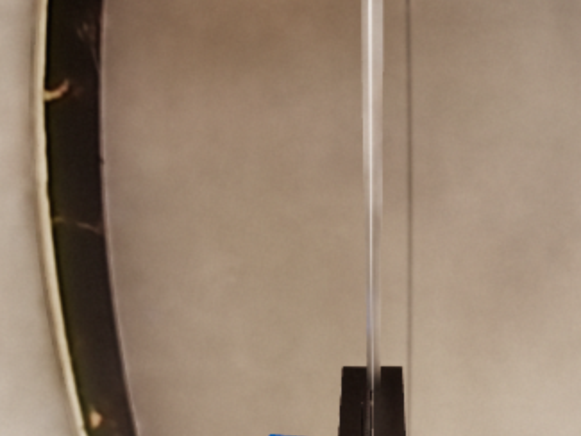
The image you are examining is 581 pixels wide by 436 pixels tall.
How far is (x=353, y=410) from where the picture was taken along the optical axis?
109 millimetres

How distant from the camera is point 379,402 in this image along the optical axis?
110 mm

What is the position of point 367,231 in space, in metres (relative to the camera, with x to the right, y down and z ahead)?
(0.012, 0.002, 0.086)

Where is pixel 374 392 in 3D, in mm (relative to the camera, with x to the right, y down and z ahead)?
(18, 39, 112)

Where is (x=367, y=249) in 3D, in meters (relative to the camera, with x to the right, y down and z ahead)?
(0.013, 0.005, 0.088)

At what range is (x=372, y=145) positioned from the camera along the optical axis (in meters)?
0.076

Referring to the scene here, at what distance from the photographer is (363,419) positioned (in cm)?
10.6

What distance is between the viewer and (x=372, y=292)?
93 millimetres

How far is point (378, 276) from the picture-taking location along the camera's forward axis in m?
0.091

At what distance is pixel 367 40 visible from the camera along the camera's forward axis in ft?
0.217

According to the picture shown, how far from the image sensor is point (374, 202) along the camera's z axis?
8.2 centimetres

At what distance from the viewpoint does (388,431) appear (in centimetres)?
10.4
